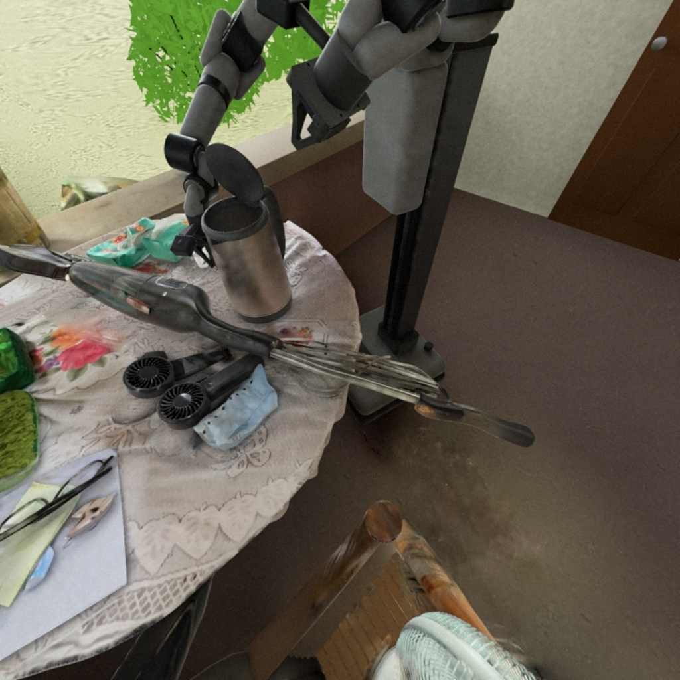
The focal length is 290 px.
<question>Is the long dark appliance at [157, 296] more distant from the camera than 100 centimeters?
(a) Yes
(b) No</question>
<answer>(b) No</answer>
<question>Could you check if the white paper sheet at [32, 611] is closer to the camera than 72 centimeters?
(a) Yes
(b) No</question>
<answer>(a) Yes</answer>
<question>Of point [371, 435] and the silver kettle at [262, 274], which sits deeper in the scene?
(a) point [371, 435]
(b) the silver kettle at [262, 274]</question>
<answer>(a) point [371, 435]</answer>
<question>How far off is the black handheld fan at [173, 404] from the silver kettle at [262, 274]?
(a) 28.2 centimeters
(b) 18.4 centimeters</question>
<answer>(a) 28.2 centimeters</answer>
<question>From the white paper sheet at [32, 611], how far is the long dark appliance at [157, 296]?
(a) 26.5 centimeters
(b) 48.0 centimeters</question>
<answer>(b) 48.0 centimeters</answer>
<question>How far into the scene is point [70, 215], counting from the camera?
(a) 58.6 centimeters
(b) 102.8 centimeters
(c) 19.1 centimeters
(d) 33.4 centimeters</question>
<answer>(b) 102.8 centimeters</answer>
